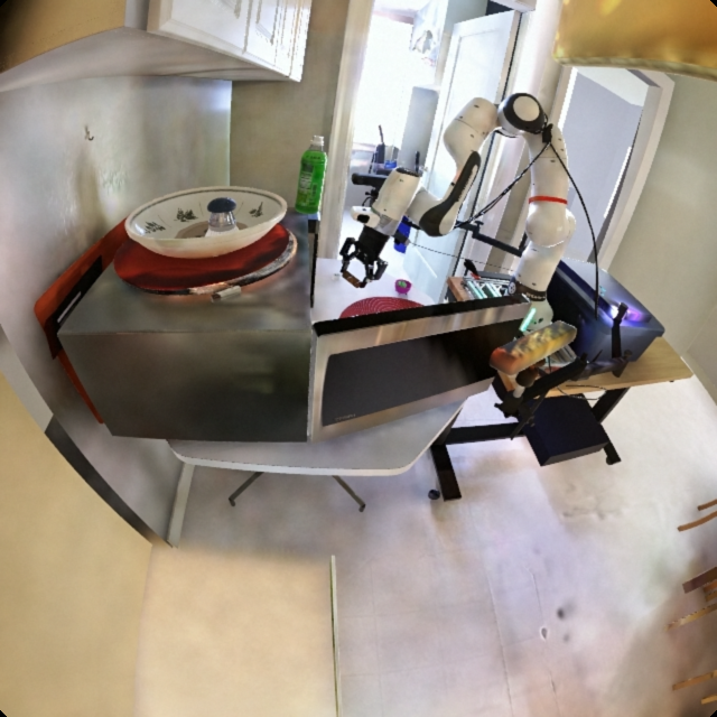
depth to the green drink bottle at [308, 194] = 78.4 centimetres.
the cabinet door at [301, 19] camera distance = 82.1 centimetres.
the surface at [89, 508] observed depth = 66.5 centimetres.
the large bowl at [163, 220] range from camera = 64.0 centimetres.
depth to the microwave at [192, 376] = 50.4 centimetres.
distance from camera to the surface at [270, 369] = 51.6 centimetres.
the surface at [26, 486] distance from viewpoint = 43.9 centimetres.
the surface at [621, 222] vs the surface at [134, 282] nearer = The surface at [134, 282].
